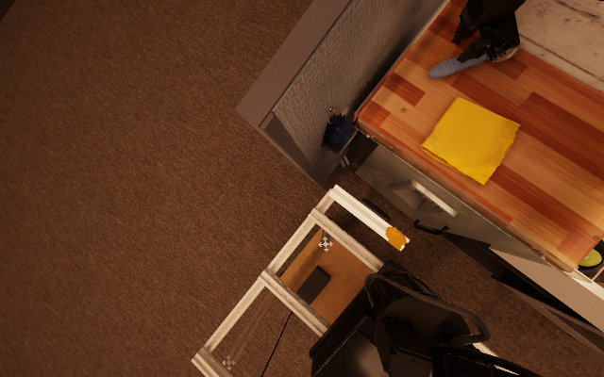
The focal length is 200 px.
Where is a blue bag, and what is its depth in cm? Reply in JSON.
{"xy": [337, 145], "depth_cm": 35.8}
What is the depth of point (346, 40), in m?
0.214
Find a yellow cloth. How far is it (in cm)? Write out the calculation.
Position in the image: (467, 127)
Opposite edges: (452, 168), (486, 110)
Apparent size = sqrt((486 - 452)^2 + (168 - 110)^2) = 67 px
True size ≈ 10.5 cm
Distance = focal length * true size / apparent size = 200 * 10.5 / 67 = 31.3 cm
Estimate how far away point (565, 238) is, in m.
0.294
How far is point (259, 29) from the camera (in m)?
0.959
